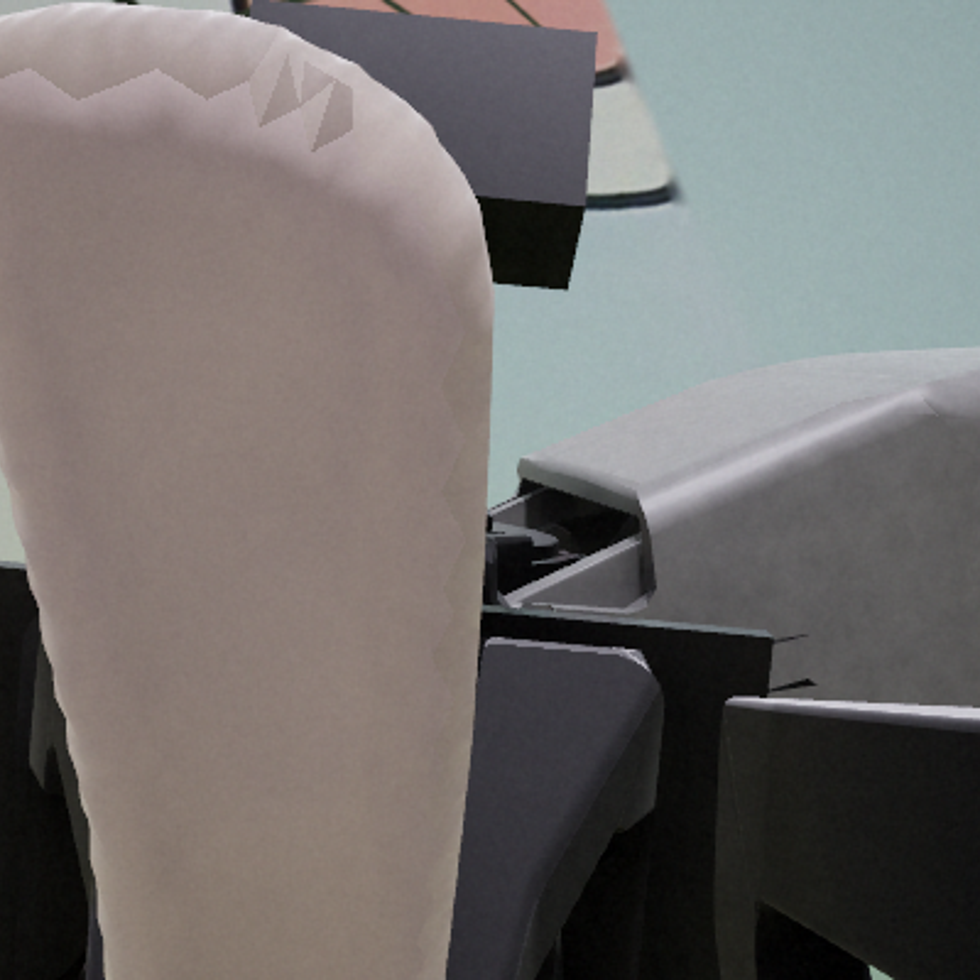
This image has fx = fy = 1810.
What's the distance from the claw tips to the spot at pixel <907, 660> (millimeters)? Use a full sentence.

The straight-line distance between the gripper tips and the spot at pixel <907, 660> is 239 millimeters.

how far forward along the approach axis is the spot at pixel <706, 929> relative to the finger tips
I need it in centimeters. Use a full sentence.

For the fingertips to be even with the spot at pixel <706, 929>, the arm must advance 10.9 centimeters.

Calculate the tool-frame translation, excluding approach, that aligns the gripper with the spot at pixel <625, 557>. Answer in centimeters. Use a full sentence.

Aligning the claw with the spot at pixel <625, 557> in gripper coordinates takes 3.7 centimeters right and 4.9 centimeters down.

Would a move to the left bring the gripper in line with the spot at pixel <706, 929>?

Nope.

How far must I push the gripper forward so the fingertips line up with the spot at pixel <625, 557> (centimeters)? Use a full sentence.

The approach-axis offset between the TCP and the spot at pixel <625, 557> is 20.7 centimeters.

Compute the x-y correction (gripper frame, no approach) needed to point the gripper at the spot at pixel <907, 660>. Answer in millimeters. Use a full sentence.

To center the spot at pixel <907, 660> on the tool axis, the gripper moves 88 millimeters right and 70 millimeters down.

